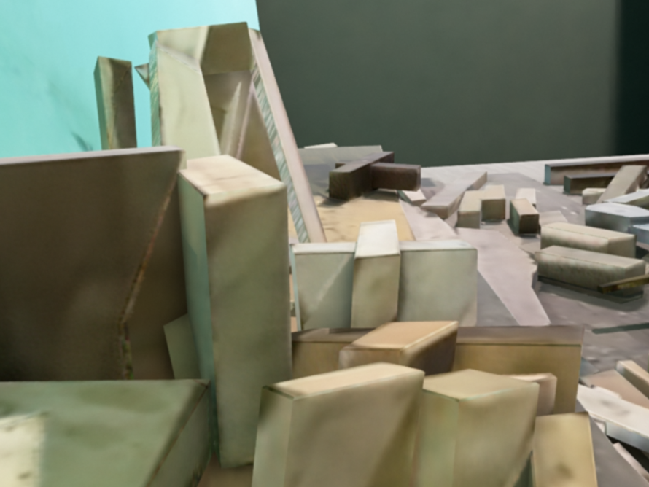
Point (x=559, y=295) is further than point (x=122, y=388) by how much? Roughly 9.3 in.
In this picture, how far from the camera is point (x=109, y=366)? About 11.0 in from the camera.
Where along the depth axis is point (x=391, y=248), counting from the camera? 11.3 in from the camera.
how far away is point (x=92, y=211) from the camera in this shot Looks like 10.3 in.
